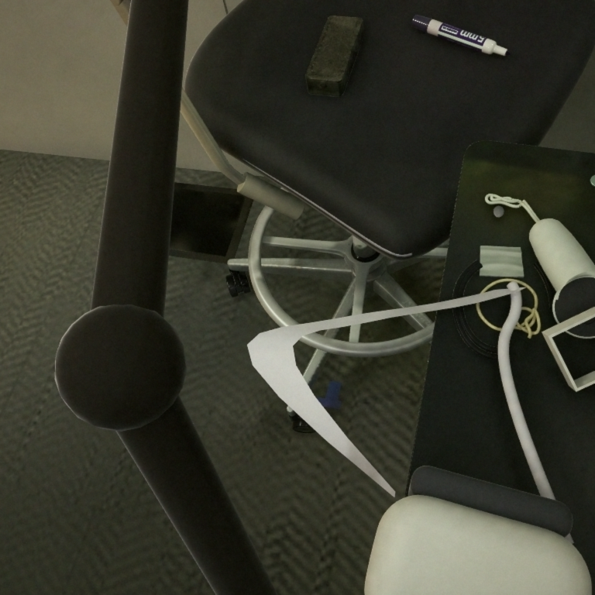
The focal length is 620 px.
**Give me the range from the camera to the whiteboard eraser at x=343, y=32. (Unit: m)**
0.837 m

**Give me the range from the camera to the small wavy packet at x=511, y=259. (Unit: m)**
0.580 m

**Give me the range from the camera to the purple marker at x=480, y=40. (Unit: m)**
0.811 m

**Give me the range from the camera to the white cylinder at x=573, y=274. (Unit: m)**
0.525 m

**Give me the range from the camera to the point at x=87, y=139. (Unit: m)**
1.801 m

